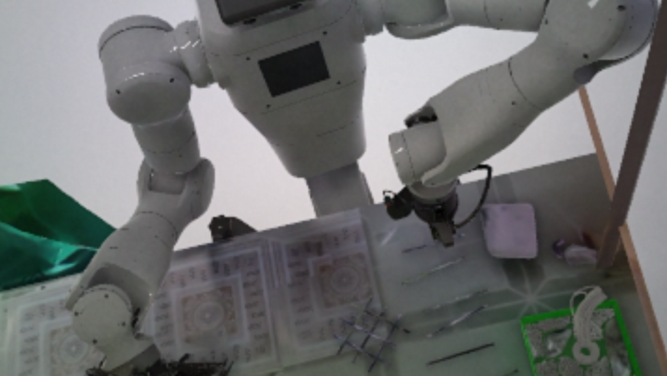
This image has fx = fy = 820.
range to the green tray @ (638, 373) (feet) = 4.1
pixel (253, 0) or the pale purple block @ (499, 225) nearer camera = pixel (253, 0)
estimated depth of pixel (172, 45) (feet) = 3.7
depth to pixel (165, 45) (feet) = 3.7
